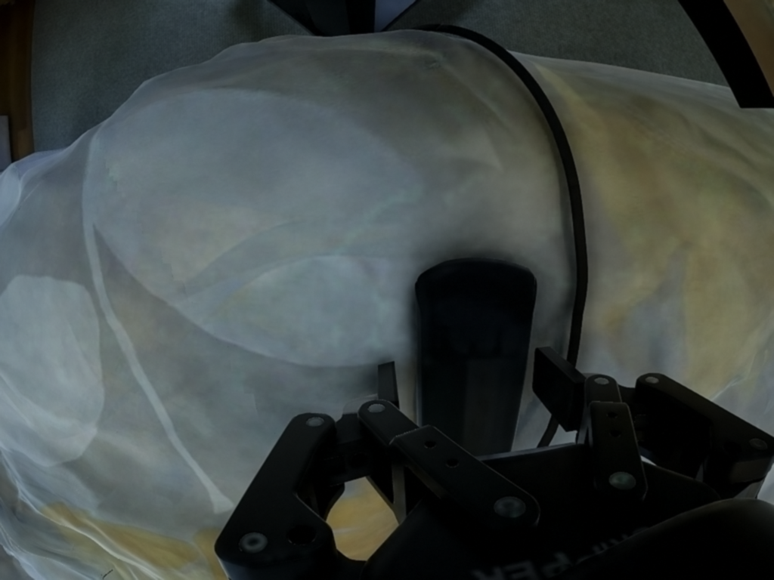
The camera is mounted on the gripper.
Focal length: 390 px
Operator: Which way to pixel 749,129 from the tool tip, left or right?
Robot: Right, I think.
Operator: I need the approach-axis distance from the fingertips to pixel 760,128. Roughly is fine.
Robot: Looks like 1cm.
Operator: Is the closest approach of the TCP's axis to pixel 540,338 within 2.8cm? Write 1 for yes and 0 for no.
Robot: 0
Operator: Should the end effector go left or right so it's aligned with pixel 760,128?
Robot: From what I can see, right.
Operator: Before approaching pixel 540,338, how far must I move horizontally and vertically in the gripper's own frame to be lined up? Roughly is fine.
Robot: Move the gripper 4cm to the right and 1cm up.
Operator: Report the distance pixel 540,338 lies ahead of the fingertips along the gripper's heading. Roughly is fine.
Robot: Approximately 1cm.
